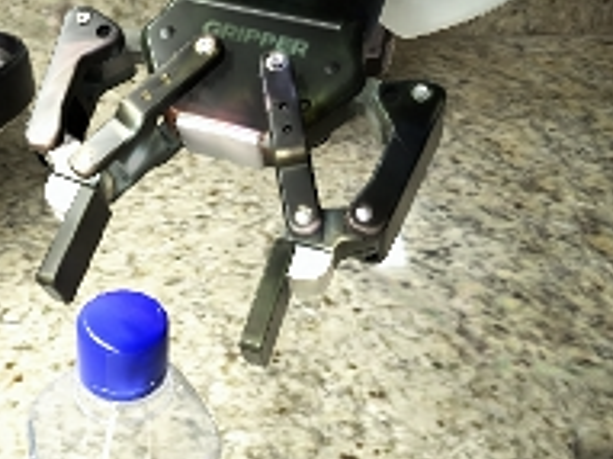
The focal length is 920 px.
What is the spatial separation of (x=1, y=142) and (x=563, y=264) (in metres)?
0.413

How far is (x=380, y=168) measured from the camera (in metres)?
0.296

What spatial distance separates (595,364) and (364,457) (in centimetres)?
16.5

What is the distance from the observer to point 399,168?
29.6 centimetres

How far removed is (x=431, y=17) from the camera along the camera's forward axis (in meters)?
0.402

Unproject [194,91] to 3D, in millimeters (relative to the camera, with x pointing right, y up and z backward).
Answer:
(-39, 48, -316)

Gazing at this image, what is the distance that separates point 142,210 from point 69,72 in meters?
0.318

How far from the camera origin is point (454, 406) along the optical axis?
0.527m

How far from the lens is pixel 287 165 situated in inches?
11.71

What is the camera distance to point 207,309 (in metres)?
0.563

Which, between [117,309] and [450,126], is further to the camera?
[450,126]

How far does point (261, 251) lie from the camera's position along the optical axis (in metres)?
0.613

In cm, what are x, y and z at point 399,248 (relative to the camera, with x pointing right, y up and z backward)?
(6.1, -1.3, -63.3)

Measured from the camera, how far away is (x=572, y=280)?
0.628 metres

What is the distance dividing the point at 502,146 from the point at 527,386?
10.28 inches

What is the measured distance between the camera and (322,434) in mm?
498

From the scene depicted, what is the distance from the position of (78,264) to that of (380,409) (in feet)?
0.845

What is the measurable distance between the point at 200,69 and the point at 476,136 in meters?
0.481

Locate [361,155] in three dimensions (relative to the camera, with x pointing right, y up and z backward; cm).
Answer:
(4.1, 5.7, -71.9)
